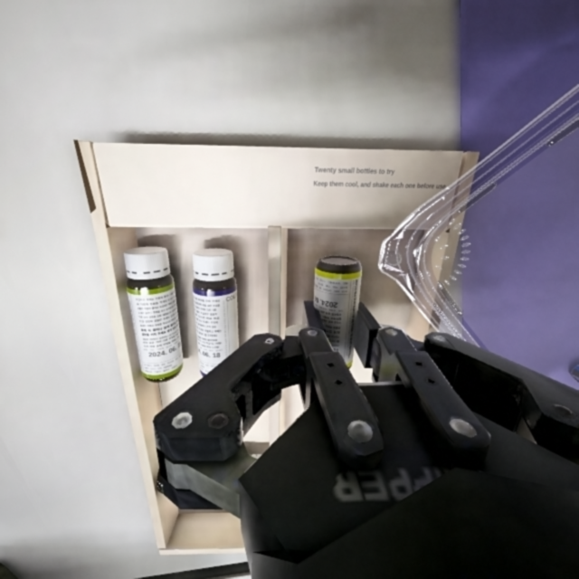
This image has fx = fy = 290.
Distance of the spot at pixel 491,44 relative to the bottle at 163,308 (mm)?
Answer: about 215 millimeters
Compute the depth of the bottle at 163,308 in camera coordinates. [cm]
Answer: about 15.8 centimeters
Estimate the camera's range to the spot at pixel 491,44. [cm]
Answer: about 14.2 centimeters
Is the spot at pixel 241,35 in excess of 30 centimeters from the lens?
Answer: no
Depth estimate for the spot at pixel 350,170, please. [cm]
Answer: about 13.5 centimeters
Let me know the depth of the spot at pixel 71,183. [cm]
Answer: about 15.7 centimeters
